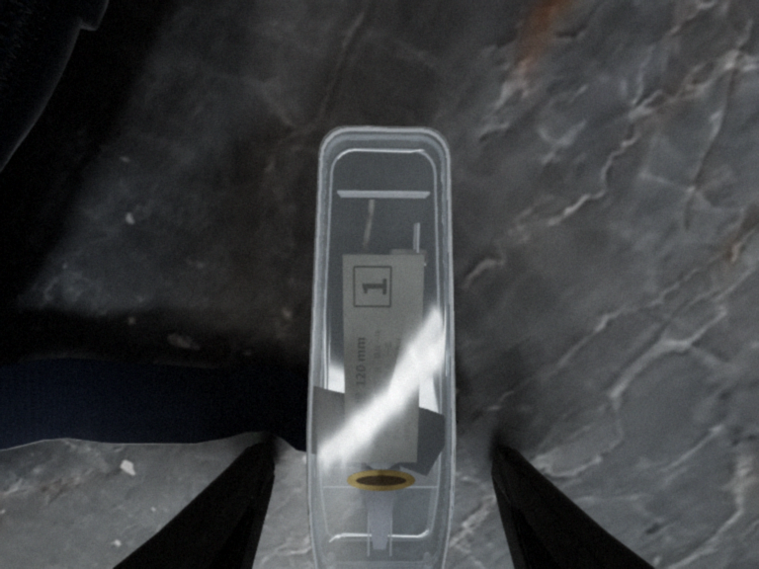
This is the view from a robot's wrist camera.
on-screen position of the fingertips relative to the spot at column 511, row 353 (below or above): Below.
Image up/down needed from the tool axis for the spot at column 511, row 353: Up.
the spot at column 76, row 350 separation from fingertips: 4 inches.
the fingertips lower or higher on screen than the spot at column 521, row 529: Higher.
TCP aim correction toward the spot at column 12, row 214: Left by 4 inches, up by 3 inches.
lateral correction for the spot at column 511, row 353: Right.
